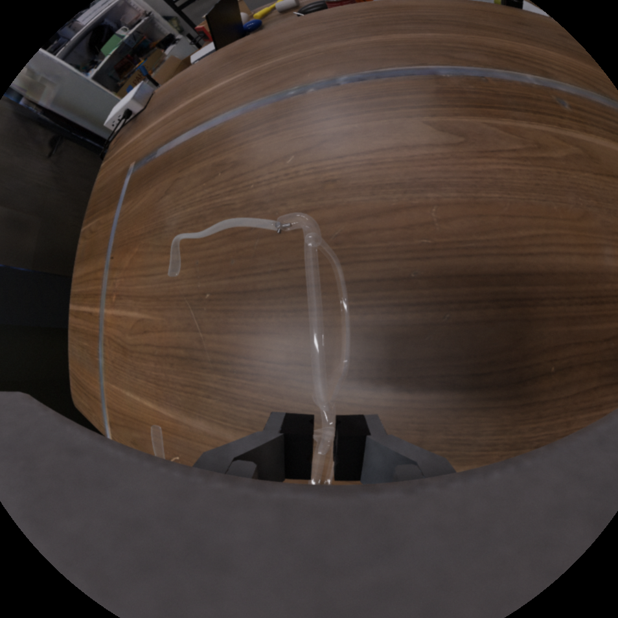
(1) Along the viewing direction, how far away is the spot at column 569, row 219?
[a] 11.3 cm
[b] 21.7 cm
Solution: [a] 11.3 cm
(2) What's nearer the camera in this picture, the spot at column 46, row 197 or the glasses @ column 323, row 293?
[a] the glasses @ column 323, row 293
[b] the spot at column 46, row 197
Solution: [a] the glasses @ column 323, row 293
(3) 30 cm: is the spot at column 464, row 133 farther than that from the camera?
[a] Yes
[b] No
Solution: [b] No
(4) what's the real distance the glasses @ column 323, row 293 to the spot at column 311, row 407
[a] 12.6 cm
[b] 6.5 cm
[c] 24.4 cm
[d] 47.2 cm
Solution: [a] 12.6 cm
